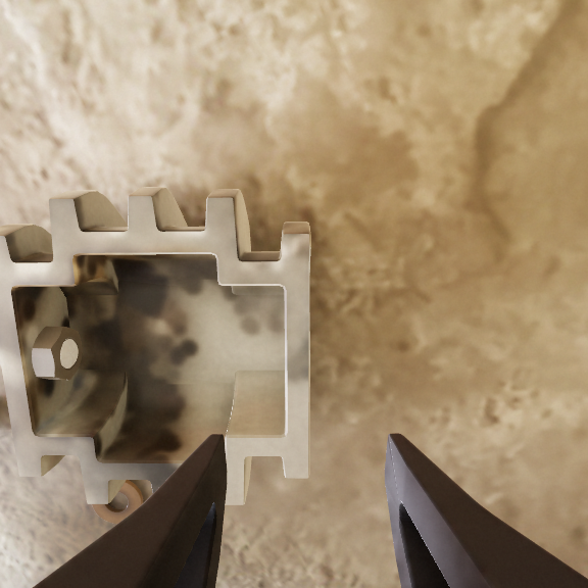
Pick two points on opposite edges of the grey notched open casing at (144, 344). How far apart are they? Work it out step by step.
Physical size ~ 9.5 cm
Endpoints: (144, 479), (146, 186)
Size in pixels = sqrt((146 - 144)**2 + (479 - 186)**2) = 293 px
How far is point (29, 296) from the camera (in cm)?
14.6
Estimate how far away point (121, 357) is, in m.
0.175
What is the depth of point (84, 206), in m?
0.136
